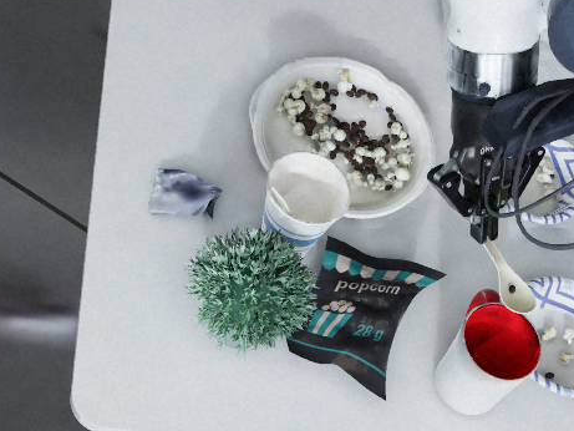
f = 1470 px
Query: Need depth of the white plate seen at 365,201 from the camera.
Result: roughly 1.7 m
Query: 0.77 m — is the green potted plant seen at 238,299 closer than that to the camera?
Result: nope
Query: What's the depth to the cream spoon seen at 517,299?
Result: roughly 1.5 m
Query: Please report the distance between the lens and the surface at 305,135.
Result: roughly 1.7 m
